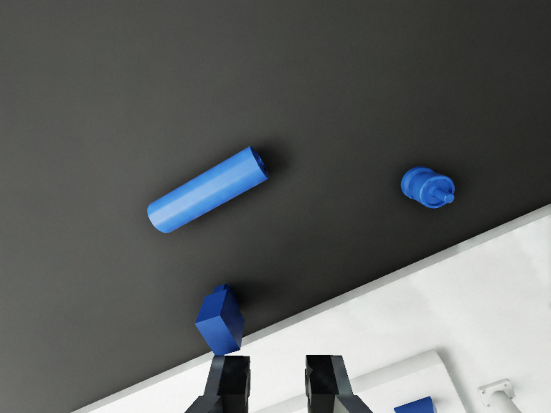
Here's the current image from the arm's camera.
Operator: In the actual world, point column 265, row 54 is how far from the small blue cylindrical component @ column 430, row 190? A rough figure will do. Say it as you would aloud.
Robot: Eight centimetres
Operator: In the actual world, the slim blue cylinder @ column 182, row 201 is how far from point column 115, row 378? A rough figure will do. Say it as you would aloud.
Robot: Thirteen centimetres
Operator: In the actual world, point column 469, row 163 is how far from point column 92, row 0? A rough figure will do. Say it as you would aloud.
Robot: Sixteen centimetres
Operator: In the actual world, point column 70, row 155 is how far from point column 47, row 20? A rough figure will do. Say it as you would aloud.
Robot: Five centimetres
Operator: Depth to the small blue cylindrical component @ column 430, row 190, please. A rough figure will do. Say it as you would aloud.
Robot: Ten centimetres
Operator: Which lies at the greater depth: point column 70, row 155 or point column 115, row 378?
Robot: Point column 115, row 378
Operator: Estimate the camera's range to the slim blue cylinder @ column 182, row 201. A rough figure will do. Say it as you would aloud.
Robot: Ten centimetres
